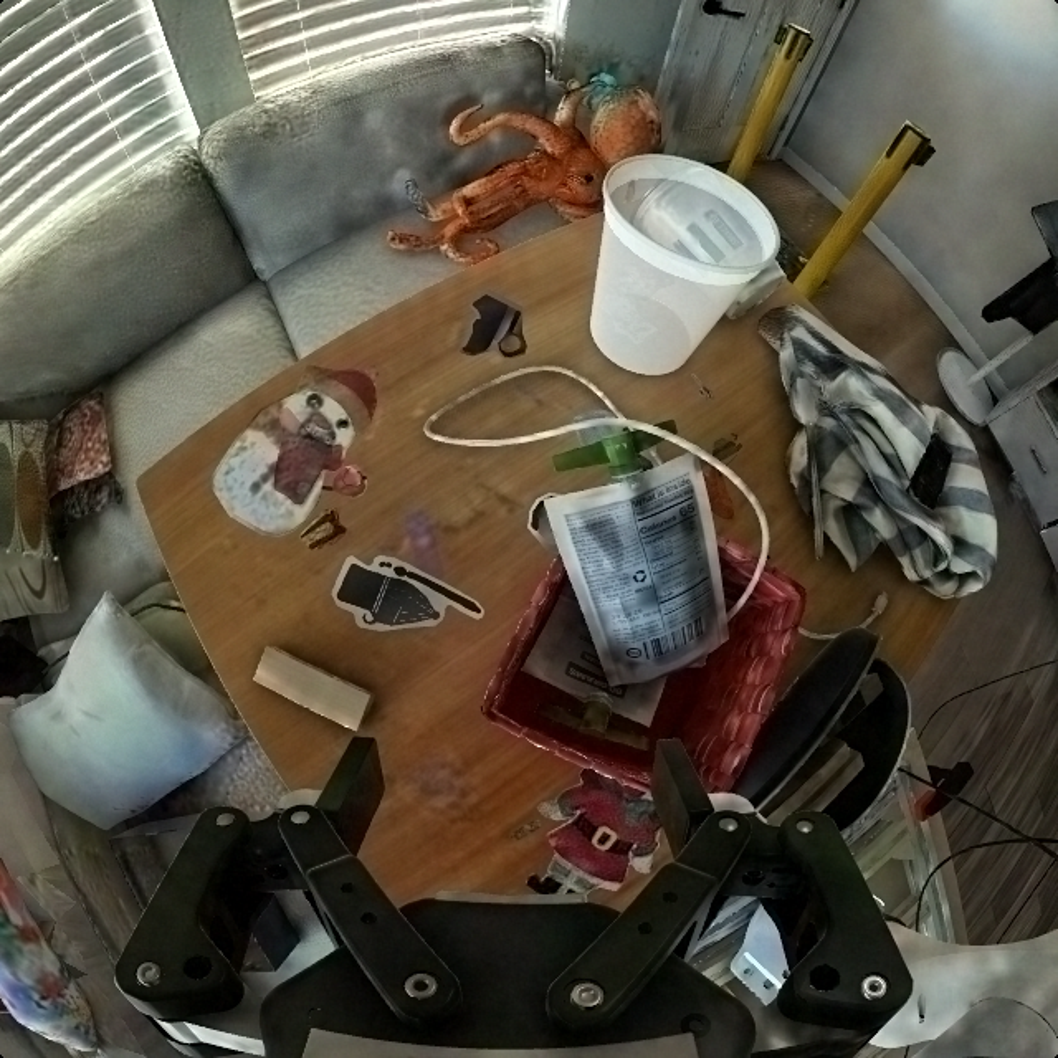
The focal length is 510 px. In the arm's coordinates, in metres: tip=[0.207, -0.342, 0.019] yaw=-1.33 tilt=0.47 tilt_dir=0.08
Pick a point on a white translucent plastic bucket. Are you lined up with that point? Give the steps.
White translucent plastic bucket: pixel (683, 243)
Going straight down, the gripper lands at: (509, 727)
Gap right in the image ≈ 0.131 m
Gap up in the image ≈ 0.330 m
Image right, in the arm's axes = (cos(yaw), sin(yaw)) = (cos(-1.33), sin(-1.33)) = (0.238, -0.971)
Image up, in the arm's axes = (-sin(yaw), cos(yaw)) = (0.971, 0.238)
Move = gap right × image right + gap up × image up = 0.131 × (0.238, -0.971) + 0.330 × (0.971, 0.238) = (0.352, -0.049) m
Target = tip + move = (0.207, -0.342) + (0.352, -0.049) = (0.559, -0.391) m
Length of the move = √(0.352² + (-0.049)²) = 0.355 m
Lined up (within 0.02 m)? 0.355 ≥ 0.02, so no
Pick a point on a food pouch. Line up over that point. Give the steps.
Food pouch: pixel (627, 599)
Going straight down, the gripper lands at: (509, 727)
Gap right in the image ≈ 0.056 m
Gap up in the image ≈ 0.060 m
Image right, in the arm's axes = (cos(yaw), sin(yaw)) = (cos(-1.33), sin(-1.33)) = (0.238, -0.971)
Image up, in the arm's axes = (-sin(yaw), cos(yaw)) = (0.971, 0.238)
Move = gap right × image right + gap up × image up = 0.056 × (0.238, -0.971) + 0.060 × (0.971, 0.238) = (0.072, -0.040) m
Target = tip + move = (0.207, -0.342) + (0.072, -0.040) = (0.279, -0.382) m
Length of the move = √(0.072² + (-0.040)²) = 0.082 m
Lined up before moving (within 0.02 m)? 0.082 ≥ 0.02, so no
